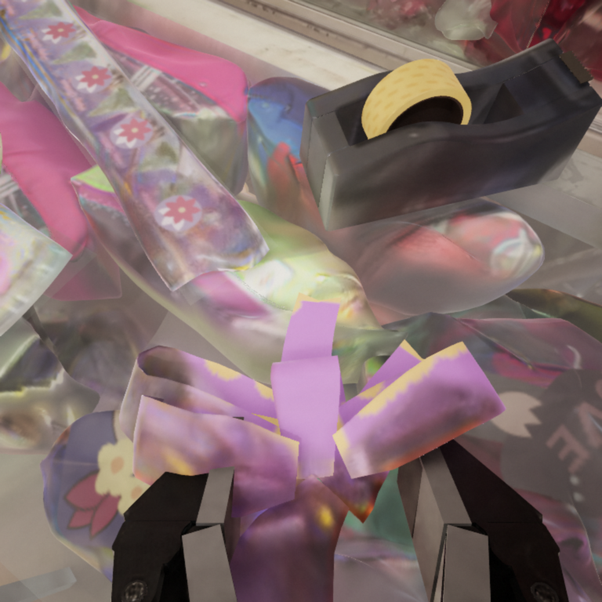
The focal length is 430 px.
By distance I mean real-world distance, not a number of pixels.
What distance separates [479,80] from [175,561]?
25.4cm

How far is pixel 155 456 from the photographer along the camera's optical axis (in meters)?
0.108

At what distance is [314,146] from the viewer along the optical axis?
0.221 m

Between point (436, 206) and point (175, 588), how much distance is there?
215 millimetres

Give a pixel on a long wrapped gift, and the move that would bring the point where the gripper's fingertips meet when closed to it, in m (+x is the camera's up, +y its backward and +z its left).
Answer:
[52, 52], offset (0.210, -0.149, 0.171)

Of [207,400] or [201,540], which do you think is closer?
[201,540]

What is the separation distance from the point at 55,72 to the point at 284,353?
0.837 feet

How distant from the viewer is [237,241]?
8.77 inches

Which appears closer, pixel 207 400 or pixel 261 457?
pixel 261 457

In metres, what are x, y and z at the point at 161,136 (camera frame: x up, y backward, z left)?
(0.097, -0.252, 0.082)

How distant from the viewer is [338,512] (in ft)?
0.346

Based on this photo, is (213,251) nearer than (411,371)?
No

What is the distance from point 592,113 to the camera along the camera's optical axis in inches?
8.24

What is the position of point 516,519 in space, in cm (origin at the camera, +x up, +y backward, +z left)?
(-4.8, -9.3, -4.7)

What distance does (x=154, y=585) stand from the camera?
8.0cm

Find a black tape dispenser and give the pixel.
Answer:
[447, 167]

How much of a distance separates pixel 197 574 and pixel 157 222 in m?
0.180

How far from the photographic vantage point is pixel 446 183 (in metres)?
0.228

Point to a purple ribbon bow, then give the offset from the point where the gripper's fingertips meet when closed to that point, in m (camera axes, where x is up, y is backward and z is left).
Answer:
[303,523], offset (-0.008, 0.029, 0.006)

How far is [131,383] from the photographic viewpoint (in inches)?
5.72
